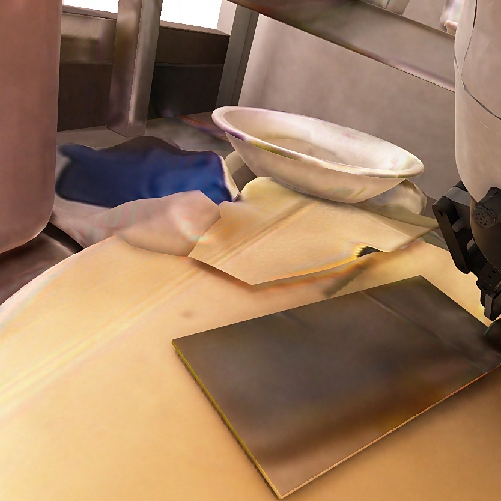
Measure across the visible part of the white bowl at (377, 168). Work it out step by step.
Real size ≈ 16.5 cm
Opposite edges: (217, 125), (400, 182)
Size in pixels = sqrt((400 - 217)^2 + (182 - 125)^2) = 192 px
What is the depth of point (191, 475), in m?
0.180
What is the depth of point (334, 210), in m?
0.401
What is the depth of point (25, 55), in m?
0.249
